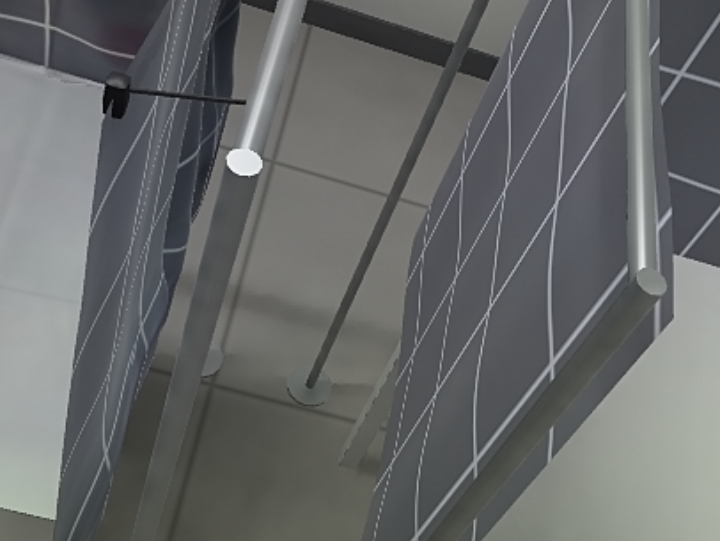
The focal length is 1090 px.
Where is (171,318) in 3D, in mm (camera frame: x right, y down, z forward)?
(-370, 94, 2165)

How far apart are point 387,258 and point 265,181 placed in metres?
0.322

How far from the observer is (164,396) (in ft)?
6.767

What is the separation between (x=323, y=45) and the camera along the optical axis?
107.97 inches

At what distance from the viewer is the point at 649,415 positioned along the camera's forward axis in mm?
1390

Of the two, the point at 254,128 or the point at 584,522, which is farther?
the point at 584,522

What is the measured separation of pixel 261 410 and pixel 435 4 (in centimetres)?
115.4

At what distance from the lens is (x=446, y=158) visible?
262.2 cm

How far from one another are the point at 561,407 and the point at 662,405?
2.635 feet

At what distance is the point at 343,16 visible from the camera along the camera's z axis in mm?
2736

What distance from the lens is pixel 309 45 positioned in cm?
272.9

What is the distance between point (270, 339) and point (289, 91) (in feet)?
2.319

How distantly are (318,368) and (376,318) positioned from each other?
25.7 cm

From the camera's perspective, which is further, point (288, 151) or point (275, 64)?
point (288, 151)

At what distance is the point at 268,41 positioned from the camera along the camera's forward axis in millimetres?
602

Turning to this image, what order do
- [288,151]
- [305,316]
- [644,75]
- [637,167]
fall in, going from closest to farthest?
[637,167]
[644,75]
[305,316]
[288,151]

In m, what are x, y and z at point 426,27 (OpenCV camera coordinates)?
(0.168, -0.614, 2.736)

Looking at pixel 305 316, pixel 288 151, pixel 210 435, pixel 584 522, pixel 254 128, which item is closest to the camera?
pixel 254 128

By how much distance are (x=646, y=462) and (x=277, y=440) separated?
2.919 ft

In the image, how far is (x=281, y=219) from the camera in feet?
7.814

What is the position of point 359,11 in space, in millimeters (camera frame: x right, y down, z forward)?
(-2, -650, 2730)

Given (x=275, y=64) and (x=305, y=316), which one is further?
(x=305, y=316)

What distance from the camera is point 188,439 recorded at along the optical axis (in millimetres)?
2025
